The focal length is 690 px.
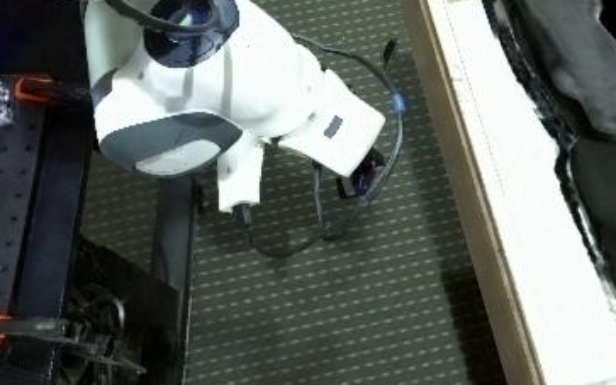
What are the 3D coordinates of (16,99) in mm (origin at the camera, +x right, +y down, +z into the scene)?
(-314, -102, 786)

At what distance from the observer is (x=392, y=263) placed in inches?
57.20

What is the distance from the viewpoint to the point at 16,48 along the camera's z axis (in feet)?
2.72

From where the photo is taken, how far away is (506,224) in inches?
27.79

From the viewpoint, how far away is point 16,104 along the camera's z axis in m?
0.79

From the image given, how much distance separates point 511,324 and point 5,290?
0.52 m

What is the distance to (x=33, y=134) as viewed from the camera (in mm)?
773

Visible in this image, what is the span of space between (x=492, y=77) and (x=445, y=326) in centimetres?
62.2

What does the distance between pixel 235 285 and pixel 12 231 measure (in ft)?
2.52

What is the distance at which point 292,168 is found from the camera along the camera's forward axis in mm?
1546

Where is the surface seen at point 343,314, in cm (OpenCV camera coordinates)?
(7.5, 25.0, 143.1)

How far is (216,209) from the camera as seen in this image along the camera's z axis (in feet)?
5.04

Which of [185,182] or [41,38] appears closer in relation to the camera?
[41,38]

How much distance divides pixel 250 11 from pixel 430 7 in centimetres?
35.8

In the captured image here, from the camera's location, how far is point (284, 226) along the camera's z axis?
1506mm

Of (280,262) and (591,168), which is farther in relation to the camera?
(280,262)

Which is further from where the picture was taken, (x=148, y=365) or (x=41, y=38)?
(x=148, y=365)
